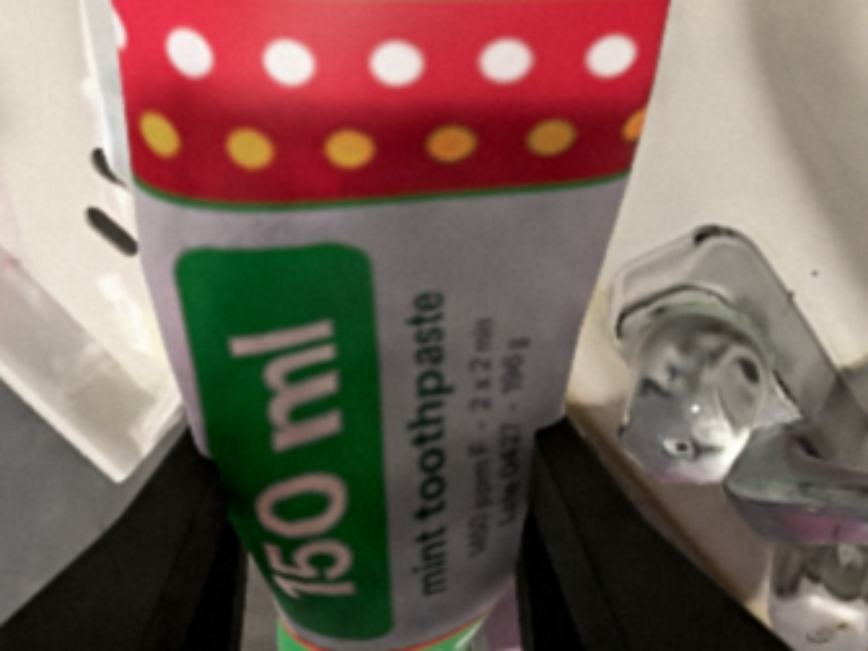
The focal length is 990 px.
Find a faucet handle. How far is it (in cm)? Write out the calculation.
Position in the image: (674, 434)
Edges: (674, 482), (715, 317)
Span in pixels = √((715 − 674)² + (482 − 317)²) = 170 px
Physical span ≈ 5.3 cm
Depth = focal length × physical span ÷ span in pixels = 990 × 5.3 ÷ 170 = 30.9 cm
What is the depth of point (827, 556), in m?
0.311
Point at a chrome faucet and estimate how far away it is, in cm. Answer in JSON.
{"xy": [830, 481], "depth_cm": 27.7}
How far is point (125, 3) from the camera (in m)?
0.076
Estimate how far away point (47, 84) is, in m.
0.202
